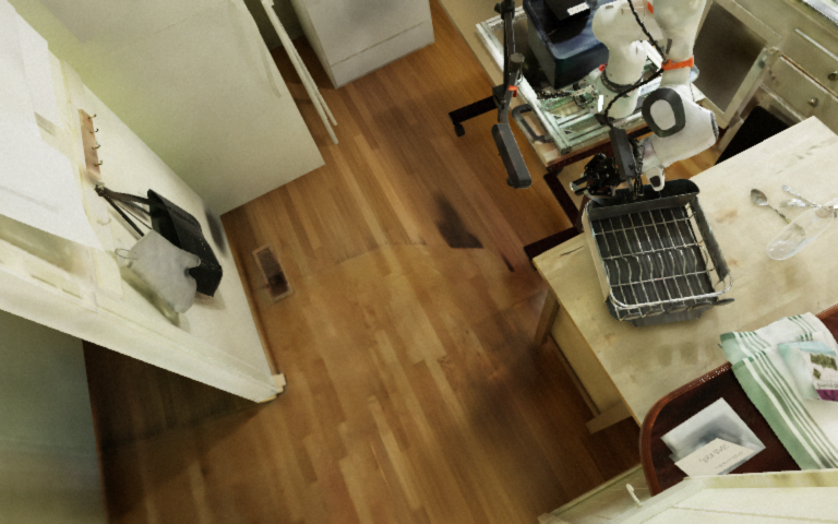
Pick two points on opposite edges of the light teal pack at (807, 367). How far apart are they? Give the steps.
True span ≈ 13.8 cm
Edges: (807, 340), (807, 398)
Span in pixels = 398 - 340 = 58 px
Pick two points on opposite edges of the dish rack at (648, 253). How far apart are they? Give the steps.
True span ≈ 34.1 cm
Edges: (594, 262), (717, 243)
Span in pixels = sqrt((717 - 594)^2 + (262 - 243)^2) = 124 px
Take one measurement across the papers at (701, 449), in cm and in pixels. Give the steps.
True span ≈ 18.7 cm
Edges: (677, 466), (743, 422)
Span in pixels = sqrt((743 - 677)^2 + (466 - 422)^2) = 79 px
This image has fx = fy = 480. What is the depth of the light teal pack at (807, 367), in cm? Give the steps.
Depth = focal length * true span / span in pixels = 480 * 13.8 / 58 = 114.2 cm
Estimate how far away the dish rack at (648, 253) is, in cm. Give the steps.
Depth = focal length * true span / span in pixels = 480 * 34.1 / 124 = 132.0 cm
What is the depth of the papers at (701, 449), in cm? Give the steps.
Depth = focal length * true span / span in pixels = 480 * 18.7 / 79 = 113.6 cm
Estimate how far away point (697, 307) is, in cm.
128.7
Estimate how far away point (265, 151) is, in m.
2.708
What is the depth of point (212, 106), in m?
2.339
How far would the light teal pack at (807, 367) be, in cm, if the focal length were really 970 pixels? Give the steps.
Depth = focal length * true span / span in pixels = 970 * 13.8 / 58 = 230.8 cm
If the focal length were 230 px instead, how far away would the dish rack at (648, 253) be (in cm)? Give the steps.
Depth = focal length * true span / span in pixels = 230 * 34.1 / 124 = 63.2 cm
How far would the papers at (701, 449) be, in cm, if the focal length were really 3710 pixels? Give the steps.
Depth = focal length * true span / span in pixels = 3710 * 18.7 / 79 = 878.2 cm
